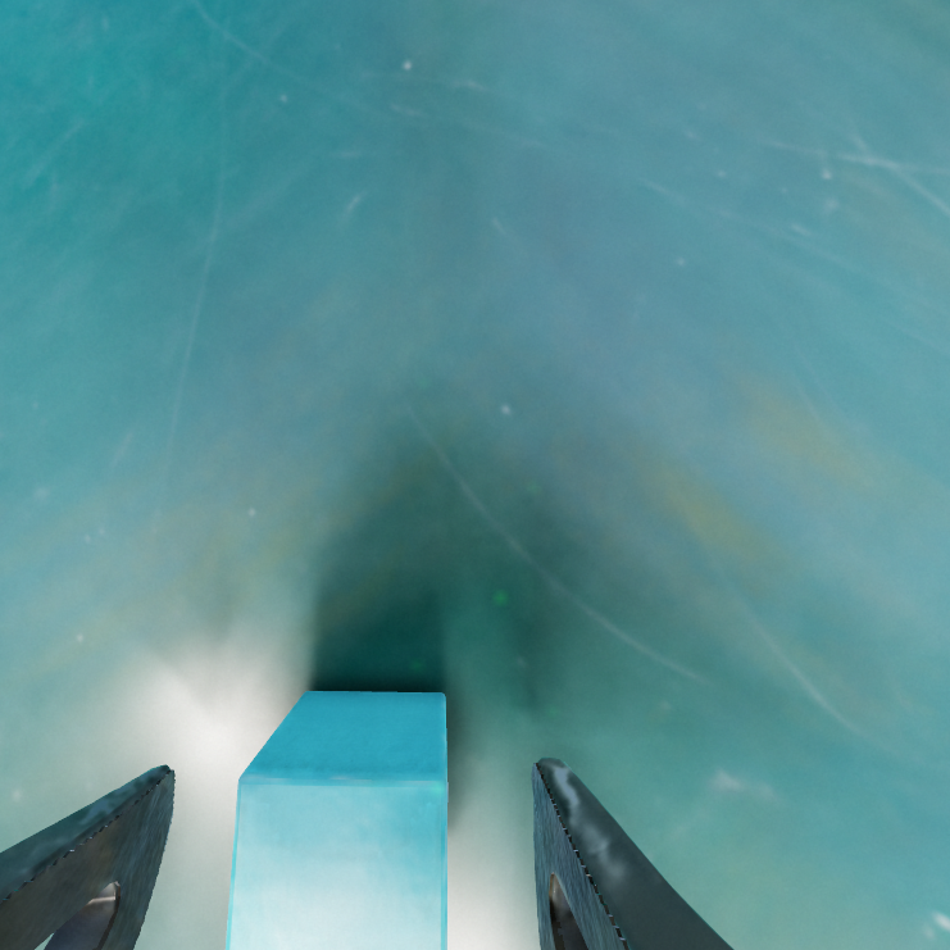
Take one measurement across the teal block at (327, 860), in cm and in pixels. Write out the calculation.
True span ~ 2.9 cm
Opposite edges: (232, 859), (447, 863)
Span in the image = sqrt((447 - 232)**2 + (863 - 859)**2) = 215 px
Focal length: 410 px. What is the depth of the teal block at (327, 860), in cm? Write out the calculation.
Distance from the camera = focal length * true span / span in the image = 410 * 2.9 / 215 = 5.5 cm
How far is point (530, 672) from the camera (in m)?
0.09
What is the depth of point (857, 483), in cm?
9.2
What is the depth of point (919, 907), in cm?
7.9
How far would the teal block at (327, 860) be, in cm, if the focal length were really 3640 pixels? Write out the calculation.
Distance from the camera = focal length * true span / span in the image = 3640 * 2.9 / 215 = 49.1 cm
